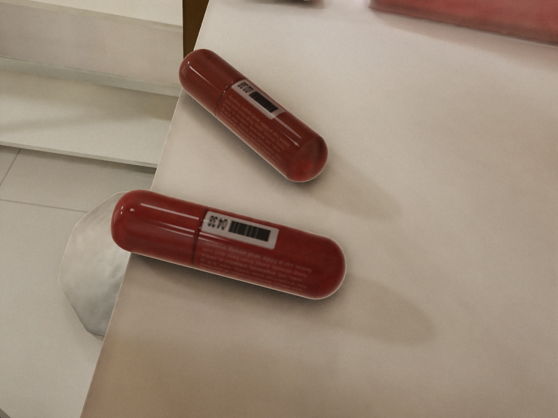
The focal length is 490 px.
How far is the red lipstick tube at <224, 95> from me, looking through this camera? I need it in inches. Reply in plain English. 7.9 inches from the camera.
Which is further off, the surface at <185, 249> or the surface at <126, 262>? Reply in plain English. The surface at <126, 262> is deeper.
what is distance of the surface at <253, 220> to the camera
I need it in inches. Reply in plain English. Looks like 6.3 inches.
Please determine how far apart the surface at <137, 190> and the surface at <192, 69> are. I need it in inches. Reply in plain English. Around 2.7 inches.
Work out how far the surface at <185, 249> is from the red lipstick tube at <224, 95>. I need it in inches. Reply in plain English. About 2.9 inches.
What distance is the surface at <192, 69> from the camera at? I need it in inches. Reply in plain English. Approximately 8.1 inches.
The surface at <82, 262> further away than the surface at <238, 225>? Write 1 for yes and 0 for no. 1
What's the z-distance of the surface at <137, 190> from the camera? I need it in inches. Reply in plain English. Maybe 6.4 inches.
